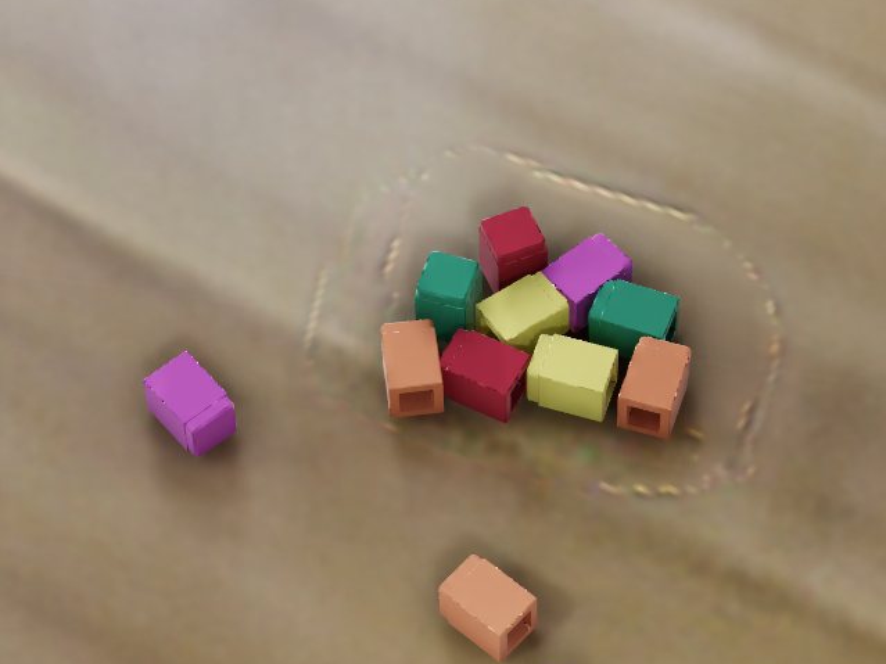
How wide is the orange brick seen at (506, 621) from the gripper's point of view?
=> 13 mm
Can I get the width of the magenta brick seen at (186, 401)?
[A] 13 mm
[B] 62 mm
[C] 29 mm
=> A
